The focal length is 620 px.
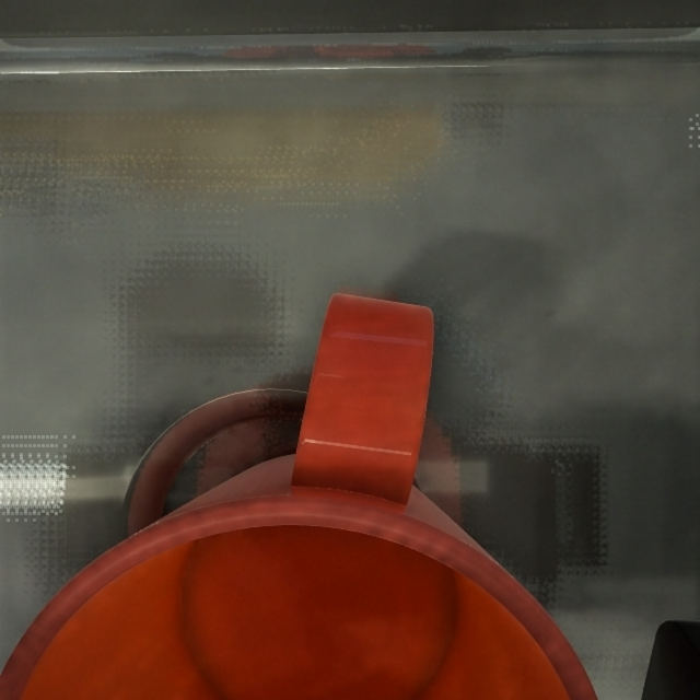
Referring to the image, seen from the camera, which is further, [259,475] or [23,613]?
[23,613]

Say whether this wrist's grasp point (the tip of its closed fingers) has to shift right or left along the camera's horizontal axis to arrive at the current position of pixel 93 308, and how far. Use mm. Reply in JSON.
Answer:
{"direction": "left", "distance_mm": 33}

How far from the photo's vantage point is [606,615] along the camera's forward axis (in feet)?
0.32

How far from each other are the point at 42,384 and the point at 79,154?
0.03 m

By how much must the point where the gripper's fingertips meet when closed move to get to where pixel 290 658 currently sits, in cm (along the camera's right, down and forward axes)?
(-0.4, 1.0, 1.1)

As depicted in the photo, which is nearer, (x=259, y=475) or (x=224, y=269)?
(x=259, y=475)

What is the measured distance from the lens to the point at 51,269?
3.61 inches

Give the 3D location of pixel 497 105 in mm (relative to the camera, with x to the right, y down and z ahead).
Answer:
(21, -35, 89)

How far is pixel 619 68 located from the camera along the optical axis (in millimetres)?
88

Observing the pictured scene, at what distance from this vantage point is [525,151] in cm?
9.0

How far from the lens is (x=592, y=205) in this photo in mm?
90

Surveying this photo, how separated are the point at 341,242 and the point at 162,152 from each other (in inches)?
1.13

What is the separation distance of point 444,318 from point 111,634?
0.06 metres

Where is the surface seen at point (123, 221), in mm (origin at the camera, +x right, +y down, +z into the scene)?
(-33, -19, 91)

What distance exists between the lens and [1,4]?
76 millimetres

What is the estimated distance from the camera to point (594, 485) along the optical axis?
0.10m

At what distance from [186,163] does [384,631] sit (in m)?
0.07

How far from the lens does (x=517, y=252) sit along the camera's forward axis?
9.1cm

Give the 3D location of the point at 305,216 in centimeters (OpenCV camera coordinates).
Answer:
(-0.6, -1.9, 9.1)

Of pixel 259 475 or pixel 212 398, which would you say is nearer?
pixel 259 475

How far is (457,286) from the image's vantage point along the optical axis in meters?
0.09

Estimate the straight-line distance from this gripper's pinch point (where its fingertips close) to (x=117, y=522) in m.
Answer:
0.04

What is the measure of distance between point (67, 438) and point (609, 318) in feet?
0.27

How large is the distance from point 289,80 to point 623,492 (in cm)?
7.9
